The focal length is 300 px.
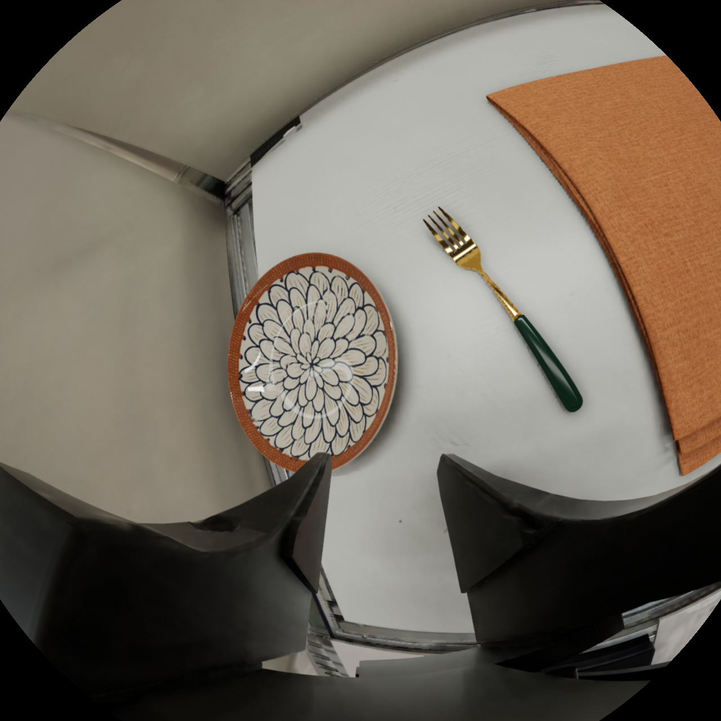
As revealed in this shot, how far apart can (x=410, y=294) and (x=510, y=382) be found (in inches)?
4.33

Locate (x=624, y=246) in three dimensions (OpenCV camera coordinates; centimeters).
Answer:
(18.8, -8.1, 14.1)

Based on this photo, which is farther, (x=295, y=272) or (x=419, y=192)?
(x=295, y=272)

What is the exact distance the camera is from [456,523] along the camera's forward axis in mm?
92

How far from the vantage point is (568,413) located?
179 millimetres

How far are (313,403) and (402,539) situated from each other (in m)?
0.157

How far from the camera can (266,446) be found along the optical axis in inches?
11.25

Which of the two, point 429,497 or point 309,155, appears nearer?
point 429,497

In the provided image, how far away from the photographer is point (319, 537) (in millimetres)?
85

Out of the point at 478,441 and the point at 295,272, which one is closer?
the point at 478,441

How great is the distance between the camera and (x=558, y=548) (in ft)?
0.128

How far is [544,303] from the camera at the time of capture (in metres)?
0.191

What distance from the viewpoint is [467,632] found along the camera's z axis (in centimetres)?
19.9

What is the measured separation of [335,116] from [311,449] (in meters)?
0.417

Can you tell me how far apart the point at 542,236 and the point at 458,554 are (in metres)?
0.225

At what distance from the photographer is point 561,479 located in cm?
17.7

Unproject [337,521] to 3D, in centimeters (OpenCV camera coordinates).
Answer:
(-2.3, 16.6, 27.5)
